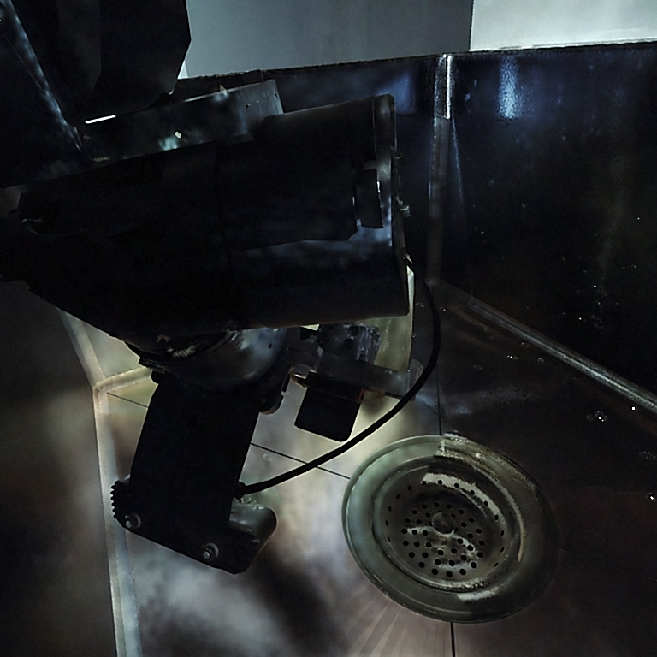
Given the spot at (x=288, y=193) and the sink strainer at (x=471, y=533), return the one closer to the camera. Answer in a sentence.

Measured from the camera, the closer of the spot at (x=288, y=193) and the sink strainer at (x=471, y=533) is the spot at (x=288, y=193).

If I'm looking through this camera, how far away is the spot at (x=516, y=544)? In metres, please. Answer in a sentence.

The spot at (x=516, y=544) appears at a camera distance of 0.237 m.

I need the actual distance from the spot at (x=516, y=544) to the sink strainer at (x=471, y=533), not the on-screen one. In metres, please. Answer in a sentence.

The sink strainer at (x=471, y=533) lies at a distance from the spot at (x=516, y=544) of about 0.031 m.

Give the depth of the spot at (x=115, y=304) relative to the camera. In metres, please. Answer in a sentence.

The spot at (x=115, y=304) appears at a camera distance of 0.124 m.

